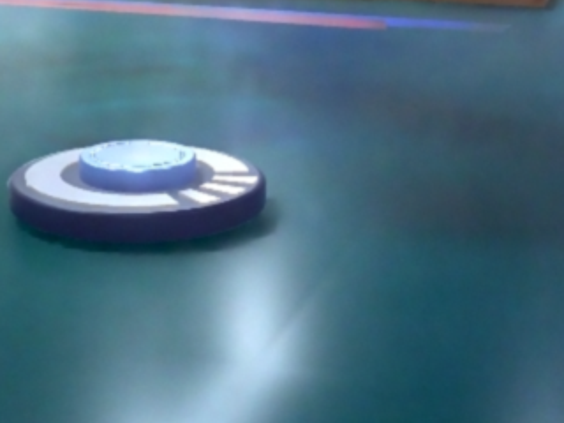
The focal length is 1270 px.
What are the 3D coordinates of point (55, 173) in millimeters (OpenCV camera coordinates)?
(-37, -6, 205)

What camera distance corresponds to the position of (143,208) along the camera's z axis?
19.0 centimetres

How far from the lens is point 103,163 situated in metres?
0.201

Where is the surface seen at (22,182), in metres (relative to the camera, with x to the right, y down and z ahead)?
(-0.042, -0.005, 0.202)

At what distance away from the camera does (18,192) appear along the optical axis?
0.197 meters

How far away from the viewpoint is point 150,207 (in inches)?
7.48

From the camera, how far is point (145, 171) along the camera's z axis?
0.648 ft

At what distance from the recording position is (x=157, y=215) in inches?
7.40

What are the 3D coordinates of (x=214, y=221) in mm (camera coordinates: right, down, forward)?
(-10, 1, 192)

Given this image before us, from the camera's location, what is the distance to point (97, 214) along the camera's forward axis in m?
0.188

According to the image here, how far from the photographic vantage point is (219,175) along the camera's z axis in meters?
0.208

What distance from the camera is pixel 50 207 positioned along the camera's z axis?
0.191 m
